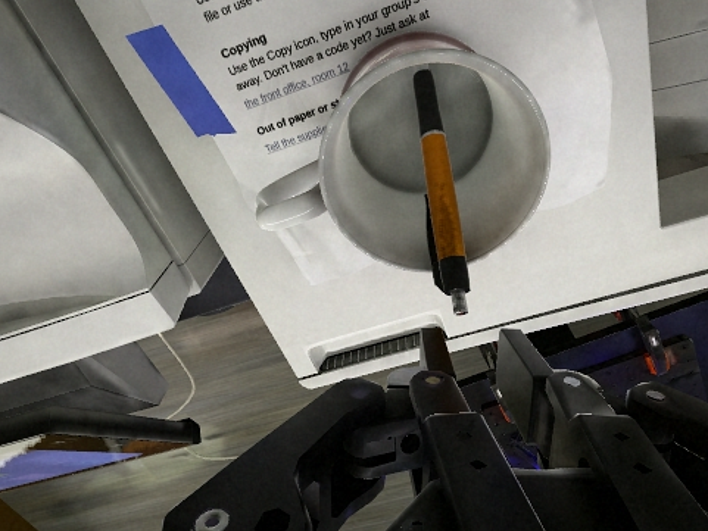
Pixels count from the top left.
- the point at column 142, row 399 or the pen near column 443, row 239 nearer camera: The pen near column 443, row 239
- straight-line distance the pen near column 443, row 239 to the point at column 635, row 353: 0.578 m
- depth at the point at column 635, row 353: 0.635 m
